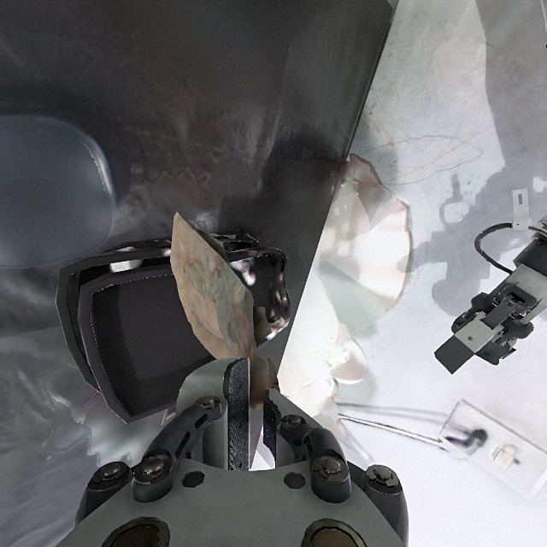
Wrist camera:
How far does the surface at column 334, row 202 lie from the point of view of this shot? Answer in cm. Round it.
59 centimeters
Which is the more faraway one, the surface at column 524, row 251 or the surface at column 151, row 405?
the surface at column 151, row 405
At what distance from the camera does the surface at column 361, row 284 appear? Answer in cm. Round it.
56 centimeters
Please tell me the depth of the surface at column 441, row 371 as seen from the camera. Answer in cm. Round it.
47 centimeters
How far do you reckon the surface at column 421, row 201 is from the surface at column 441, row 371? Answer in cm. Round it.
29 centimeters
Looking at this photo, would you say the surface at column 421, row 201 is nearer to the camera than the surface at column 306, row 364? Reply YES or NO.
YES
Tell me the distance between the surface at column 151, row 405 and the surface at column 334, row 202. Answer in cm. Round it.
48 centimeters
